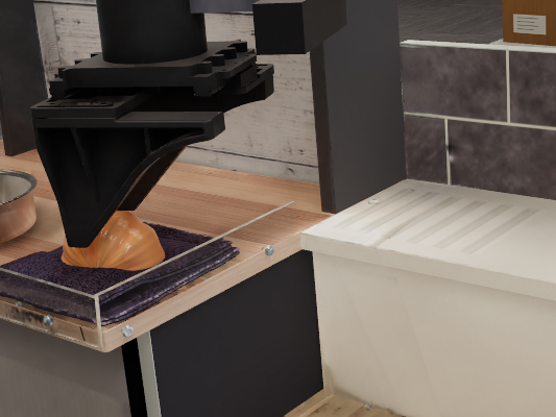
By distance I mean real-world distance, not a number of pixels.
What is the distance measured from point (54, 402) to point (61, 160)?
16.0cm

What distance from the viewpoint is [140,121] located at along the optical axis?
1.870 ft

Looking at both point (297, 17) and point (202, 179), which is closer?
point (297, 17)

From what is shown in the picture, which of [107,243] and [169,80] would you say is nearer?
[169,80]

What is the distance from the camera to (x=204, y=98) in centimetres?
65.5

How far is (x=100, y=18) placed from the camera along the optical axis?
23.56 inches

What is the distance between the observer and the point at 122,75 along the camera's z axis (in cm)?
58.6

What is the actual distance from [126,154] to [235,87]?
0.224 ft

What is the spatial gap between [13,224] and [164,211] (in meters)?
0.102

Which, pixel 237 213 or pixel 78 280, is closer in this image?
pixel 78 280

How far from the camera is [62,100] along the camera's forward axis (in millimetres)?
610

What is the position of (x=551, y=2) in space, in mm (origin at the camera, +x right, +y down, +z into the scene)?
(263, -198, 1080)

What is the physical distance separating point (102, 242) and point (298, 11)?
0.183 meters

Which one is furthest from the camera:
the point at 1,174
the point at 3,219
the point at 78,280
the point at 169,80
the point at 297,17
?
the point at 1,174

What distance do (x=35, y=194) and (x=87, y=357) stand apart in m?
0.225

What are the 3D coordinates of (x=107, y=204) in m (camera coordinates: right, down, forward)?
(-0.092, -0.002, 0.613)

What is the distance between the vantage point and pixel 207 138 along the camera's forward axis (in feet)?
1.847

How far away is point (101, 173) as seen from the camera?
1.990ft

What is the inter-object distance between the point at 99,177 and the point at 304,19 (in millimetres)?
147

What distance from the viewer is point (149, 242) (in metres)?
0.645

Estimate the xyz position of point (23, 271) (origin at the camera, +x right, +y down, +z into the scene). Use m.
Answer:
(-0.145, 0.036, 0.645)

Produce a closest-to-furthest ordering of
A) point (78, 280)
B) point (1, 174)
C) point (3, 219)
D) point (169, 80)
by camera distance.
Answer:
point (169, 80) < point (78, 280) < point (3, 219) < point (1, 174)

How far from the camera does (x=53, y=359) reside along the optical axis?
666 millimetres
